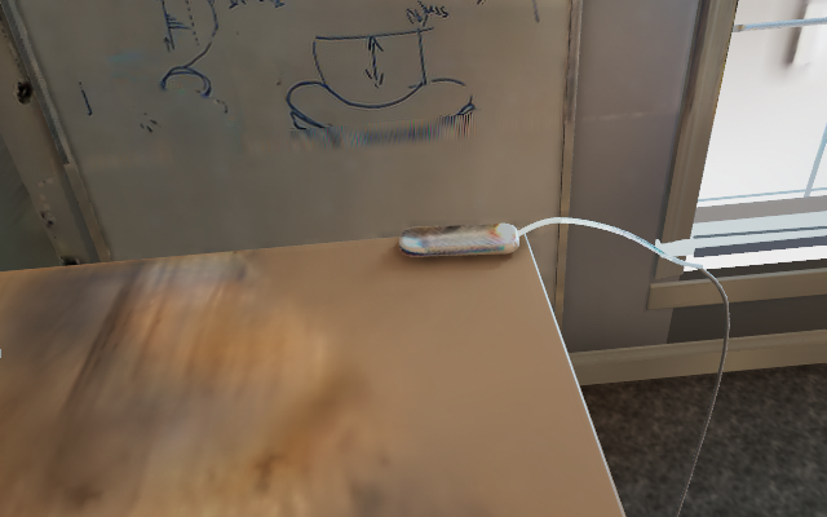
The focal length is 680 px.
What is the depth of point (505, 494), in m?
0.264
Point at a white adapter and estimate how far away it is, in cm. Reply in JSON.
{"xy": [498, 239], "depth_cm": 39.3}
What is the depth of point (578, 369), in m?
1.458
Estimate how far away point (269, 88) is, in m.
1.043
